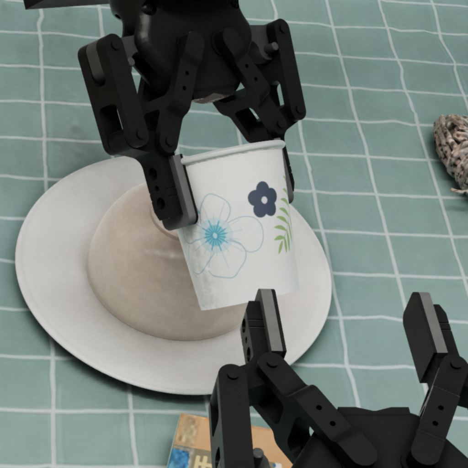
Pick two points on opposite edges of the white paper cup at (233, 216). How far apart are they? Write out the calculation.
Real size ≈ 8.2 cm
Edges: (227, 147), (242, 303)
Apparent size = √((242 - 227)² + (303 - 147)²) = 157 px
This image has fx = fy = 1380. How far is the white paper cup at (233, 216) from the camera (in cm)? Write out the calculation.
Depth = focal length × real size / apparent size = 1380 × 8.2 / 157 = 72.1 cm
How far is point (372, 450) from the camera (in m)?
0.549
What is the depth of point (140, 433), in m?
0.813
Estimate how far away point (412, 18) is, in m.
1.153
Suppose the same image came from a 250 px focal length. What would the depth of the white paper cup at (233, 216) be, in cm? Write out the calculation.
Depth = focal length × real size / apparent size = 250 × 8.2 / 157 = 13.1 cm
